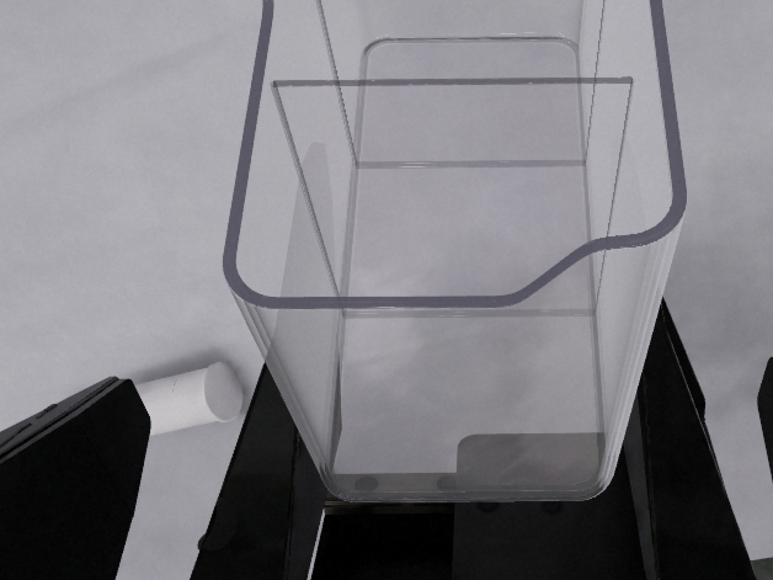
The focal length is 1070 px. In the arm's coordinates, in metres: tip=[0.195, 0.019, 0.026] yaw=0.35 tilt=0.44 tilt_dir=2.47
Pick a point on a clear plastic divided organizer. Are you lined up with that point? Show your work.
Clear plastic divided organizer: at (378, 239)
Going straight down, the gripper lands at: (456, 336)
Gap right in the picture: about -0.030 m
Gap up in the picture: about -0.013 m (measured in the arm's xy plane; from this camera angle, the point appears above the landing spot)
Picture right, in the arm's axes = (cos(yaw), sin(yaw)) = (cos(0.35), sin(0.35)) = (0.939, 0.343)
Picture up, in the arm's axes = (-sin(yaw), cos(yaw)) = (-0.343, 0.939)
Move = gap right * picture right + gap up * picture up = -0.030 * (0.939, 0.343) + (-0.013) * (-0.343, 0.939) = (-0.024, -0.022) m
Goal = tip + move = (0.195, 0.019) + (-0.024, -0.022) = (0.171, -0.003) m
Length of the move = sqrt((-0.024)^2 + (-0.022)^2) = 0.033 m
Lined up (within 0.02 m)? 0.033 >= 0.02, so no
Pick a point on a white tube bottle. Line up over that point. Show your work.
White tube bottle: at (220, 400)
Going straight down, the gripper lands at: (456, 336)
Gap right in the picture: about -0.172 m
Gap up in the picture: about -0.183 m
Picture right, in the arm's axes = (cos(yaw), sin(yaw)) = (cos(0.35), sin(0.35)) = (0.939, 0.343)
Picture up, in the arm's axes = (-sin(yaw), cos(yaw)) = (-0.343, 0.939)
Move = gap right * picture right + gap up * picture up = -0.172 * (0.939, 0.343) + (-0.183) * (-0.343, 0.939) = (-0.099, -0.231) m
Goal = tip + move = (0.195, 0.019) + (-0.099, -0.231) = (0.096, -0.212) m
Length of the move = sqrt((-0.099)^2 + (-0.231)^2) = 0.251 m
Lined up to begin with (within 0.02 m)? 0.251 >= 0.02, so no
